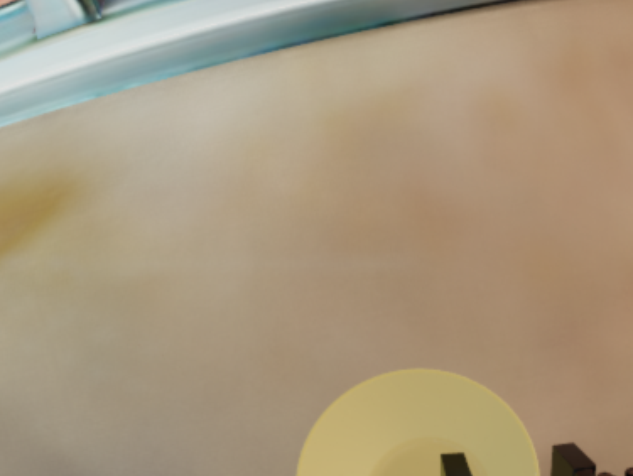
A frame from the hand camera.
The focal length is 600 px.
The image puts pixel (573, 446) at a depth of 6.8 in.
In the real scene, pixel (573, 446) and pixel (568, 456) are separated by 0.3 in, point to point.
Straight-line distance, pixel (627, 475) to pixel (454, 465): 2.0 in.
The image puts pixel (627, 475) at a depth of 5.9 in.
